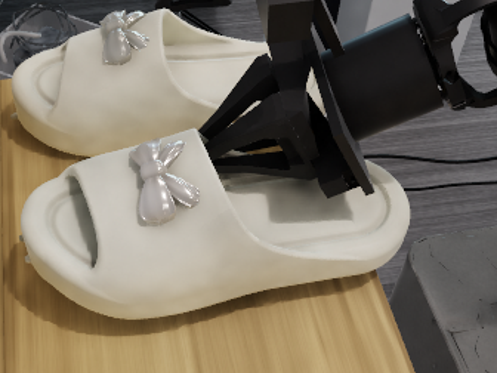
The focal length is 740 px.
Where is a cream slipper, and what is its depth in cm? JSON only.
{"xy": [191, 219], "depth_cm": 40.4}
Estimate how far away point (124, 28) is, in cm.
50.9
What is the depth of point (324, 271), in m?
0.449
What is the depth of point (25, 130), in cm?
55.7
